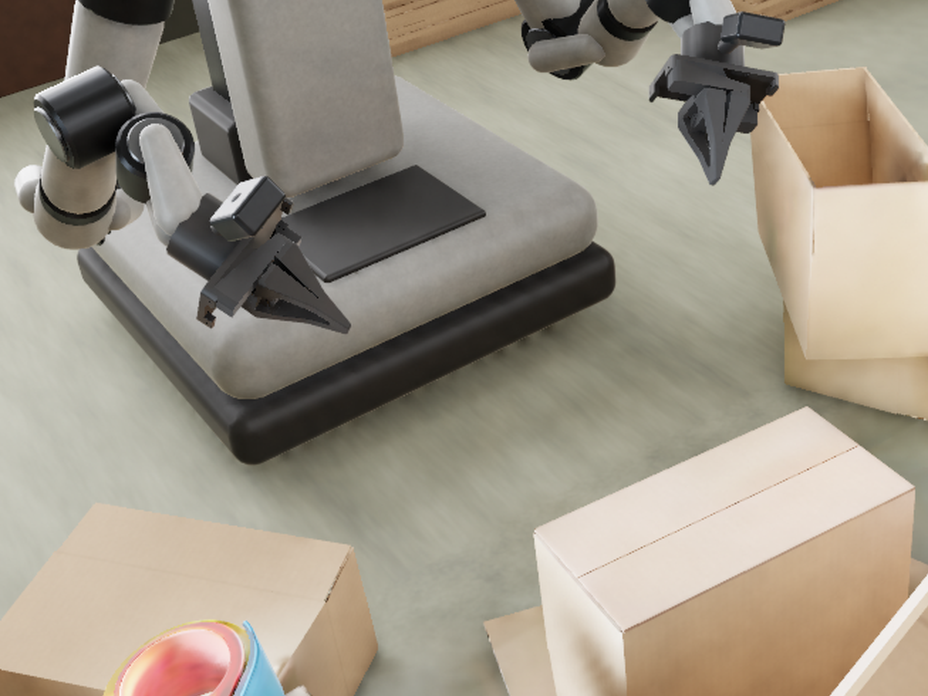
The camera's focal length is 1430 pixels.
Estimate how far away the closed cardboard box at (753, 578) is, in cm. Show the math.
True span ≈ 32.1 cm
Edge pixels: (555, 687), (915, 490)
Apparent span = sqrt((915 - 555)^2 + (687 - 490)^2) = 410 px
Depth = focal length * true span / apparent span = 1430 * 32.1 / 410 = 112.0 cm
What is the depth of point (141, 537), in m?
1.249
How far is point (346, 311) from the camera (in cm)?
145.4
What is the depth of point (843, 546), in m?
1.057
